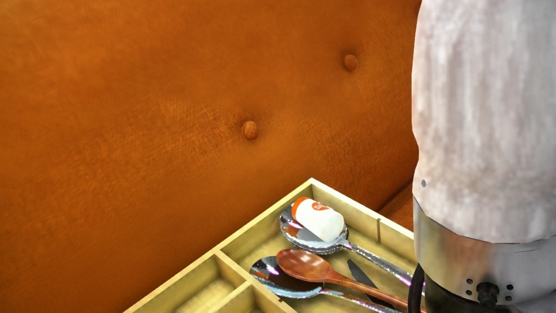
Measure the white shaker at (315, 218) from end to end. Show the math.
Actual size ≈ 6.1 cm
Edge pixels: (292, 207), (341, 231)
Apparent size = √((341 − 292)² + (231 − 207)²) = 55 px
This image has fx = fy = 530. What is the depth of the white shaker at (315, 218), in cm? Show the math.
Distance from the camera = focal length × actual size / apparent size = 530 × 6.1 / 55 = 58.8 cm
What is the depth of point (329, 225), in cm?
56.3
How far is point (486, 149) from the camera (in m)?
0.24
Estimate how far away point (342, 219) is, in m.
0.57
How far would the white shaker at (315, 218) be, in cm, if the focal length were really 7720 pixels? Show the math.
Distance from the camera = focal length × actual size / apparent size = 7720 × 6.1 / 55 = 856.2 cm
